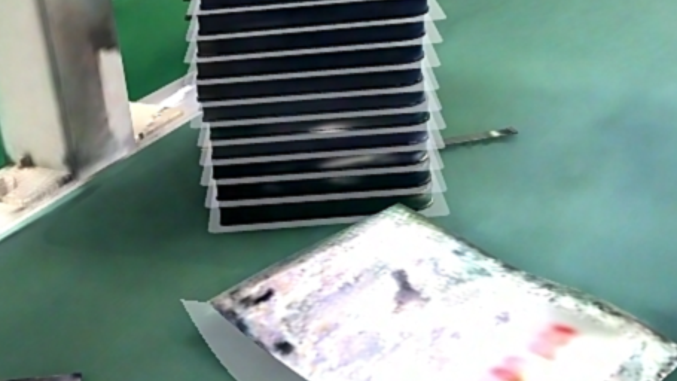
The direct distance between the thin black panel near [322, 183] and the upright post near [61, 112] works out to 13.3 centimeters.
The camera's distance to the point at [100, 252] comes out to 38.0 centimeters.
Straight-line distance, the point at [609, 18] to the point at [100, 252]: 40.5 centimeters.
From where the picture was taken, the upright post near [61, 112] is about 43.3 centimeters away.
